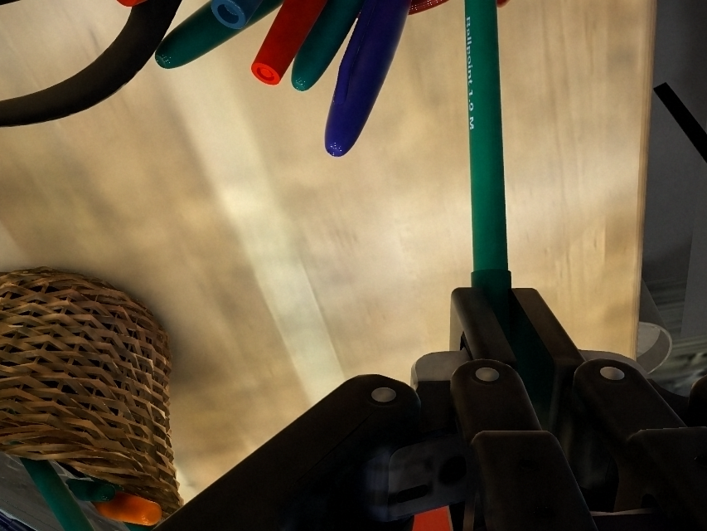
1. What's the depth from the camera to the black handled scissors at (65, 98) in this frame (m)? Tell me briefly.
Approximately 0.15 meters.
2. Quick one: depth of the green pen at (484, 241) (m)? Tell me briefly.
Approximately 0.17 meters.
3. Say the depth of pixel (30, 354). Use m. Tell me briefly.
0.32 meters, roughly.
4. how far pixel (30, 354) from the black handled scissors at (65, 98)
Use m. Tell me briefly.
About 0.20 meters, straight-line.
